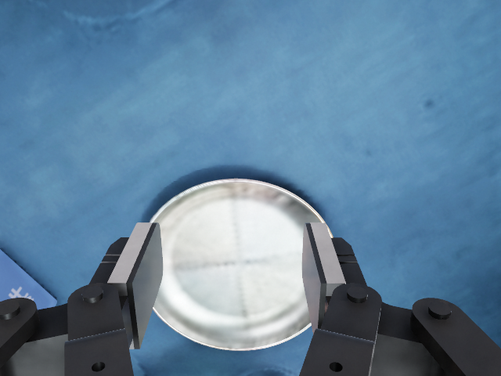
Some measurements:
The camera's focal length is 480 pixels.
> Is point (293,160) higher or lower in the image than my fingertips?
higher
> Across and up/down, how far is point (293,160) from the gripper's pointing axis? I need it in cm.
3.5 cm right / 2.6 cm down
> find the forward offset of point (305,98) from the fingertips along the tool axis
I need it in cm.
about 15.7 cm
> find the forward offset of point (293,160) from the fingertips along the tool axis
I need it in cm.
about 15.8 cm
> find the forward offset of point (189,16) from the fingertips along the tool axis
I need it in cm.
about 15.8 cm
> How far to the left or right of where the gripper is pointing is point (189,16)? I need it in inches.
1.2 in left
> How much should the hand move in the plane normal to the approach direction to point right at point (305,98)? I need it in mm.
40 mm right / 15 mm up
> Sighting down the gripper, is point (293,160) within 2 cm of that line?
no
